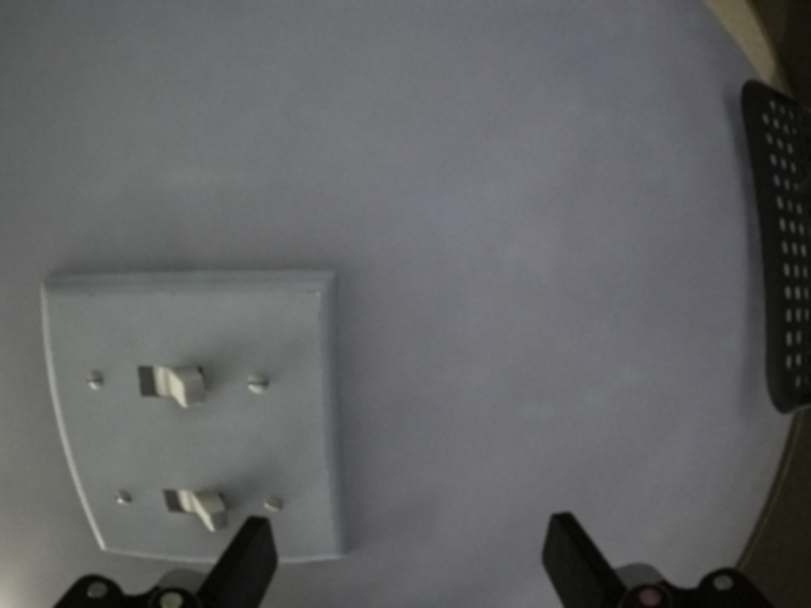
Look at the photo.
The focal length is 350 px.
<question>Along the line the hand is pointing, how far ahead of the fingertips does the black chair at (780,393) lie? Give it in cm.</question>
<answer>9.4 cm</answer>
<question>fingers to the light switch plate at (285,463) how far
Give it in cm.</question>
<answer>4.6 cm</answer>
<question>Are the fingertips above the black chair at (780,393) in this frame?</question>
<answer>No</answer>
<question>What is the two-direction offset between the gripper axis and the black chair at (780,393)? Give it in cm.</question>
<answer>36.6 cm right, 1.9 cm down</answer>
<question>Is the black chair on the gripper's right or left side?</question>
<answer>Right</answer>
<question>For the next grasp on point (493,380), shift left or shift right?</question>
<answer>Right</answer>
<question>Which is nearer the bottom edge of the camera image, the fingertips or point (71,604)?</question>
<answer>Point (71,604)</answer>
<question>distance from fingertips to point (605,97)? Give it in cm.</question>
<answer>22.7 cm</answer>
